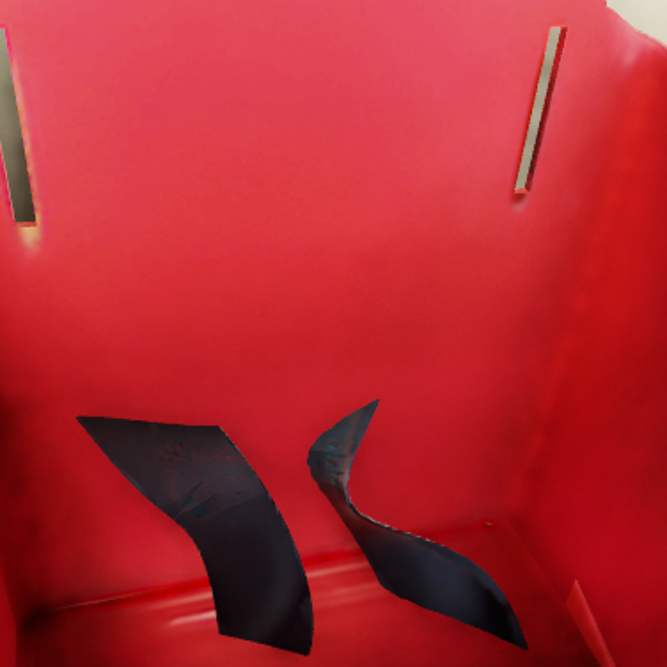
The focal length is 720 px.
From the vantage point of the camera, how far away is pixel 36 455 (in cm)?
16.4

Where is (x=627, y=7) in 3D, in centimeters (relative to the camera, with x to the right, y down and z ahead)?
(6.8, -7.5, 17.0)

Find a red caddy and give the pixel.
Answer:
[197, 485]

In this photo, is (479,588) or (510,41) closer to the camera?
(510,41)

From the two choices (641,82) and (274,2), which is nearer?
(274,2)

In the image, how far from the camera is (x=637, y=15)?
0.172 metres

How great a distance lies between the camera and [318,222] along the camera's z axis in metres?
0.156

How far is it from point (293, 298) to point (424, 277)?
1.28 inches

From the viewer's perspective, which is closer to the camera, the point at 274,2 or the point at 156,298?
the point at 274,2

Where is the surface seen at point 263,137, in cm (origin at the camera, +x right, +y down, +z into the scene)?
(-1.4, -3.9, 14.2)

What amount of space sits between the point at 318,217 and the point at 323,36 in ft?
0.119

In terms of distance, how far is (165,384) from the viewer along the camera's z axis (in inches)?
6.49

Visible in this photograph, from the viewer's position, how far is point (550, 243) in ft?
0.589

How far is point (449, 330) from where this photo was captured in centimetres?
18.4

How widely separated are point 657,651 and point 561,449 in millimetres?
52

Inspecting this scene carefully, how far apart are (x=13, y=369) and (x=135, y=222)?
0.139 feet

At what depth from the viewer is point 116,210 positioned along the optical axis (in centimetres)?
14.0

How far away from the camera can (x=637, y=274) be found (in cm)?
16.3
